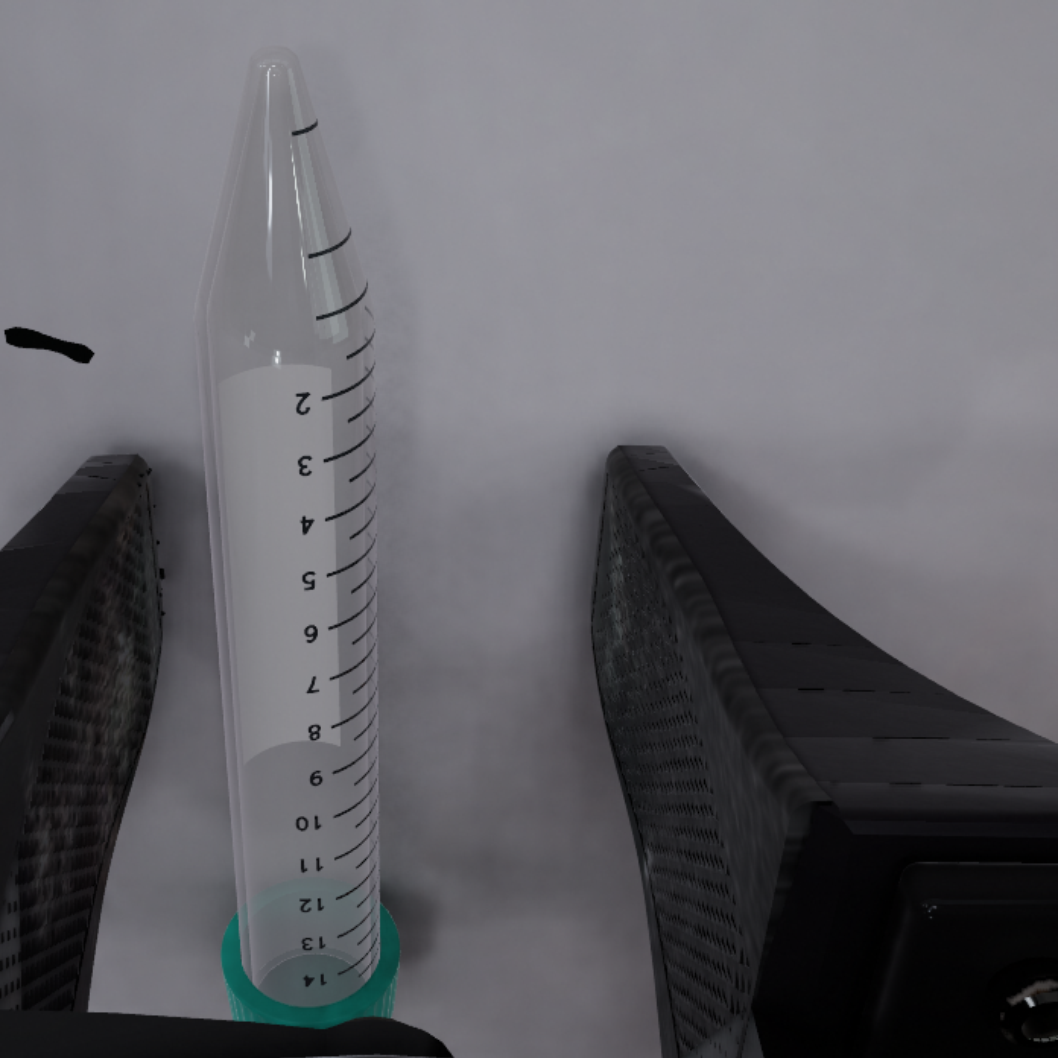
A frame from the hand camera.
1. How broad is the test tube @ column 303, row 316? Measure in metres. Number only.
0.016
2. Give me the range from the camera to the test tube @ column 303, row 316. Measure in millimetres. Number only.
120
